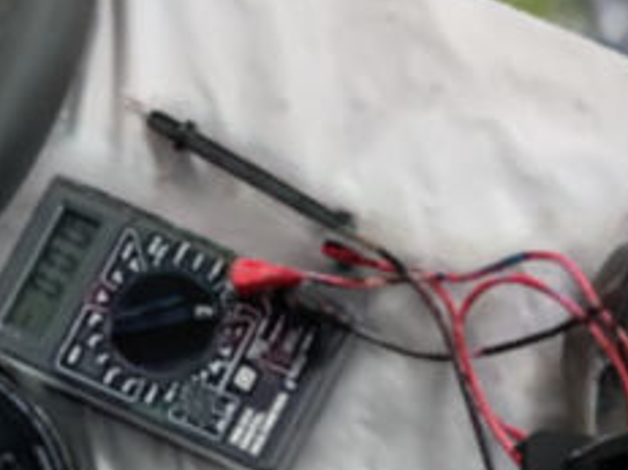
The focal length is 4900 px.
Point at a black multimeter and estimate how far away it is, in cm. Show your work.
Location: (126, 281)
Edges: (10, 255), (326, 403)
Apparent span = √((326 - 10)² + (403 - 255)²) = 349 px
True span ≈ 13.0 cm
Distance from the camera = focal length · true span / apparent span = 4900 · 13.0 / 349 = 182.5 cm
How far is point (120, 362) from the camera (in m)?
1.772
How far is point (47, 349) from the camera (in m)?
1.778
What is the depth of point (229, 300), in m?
1.774
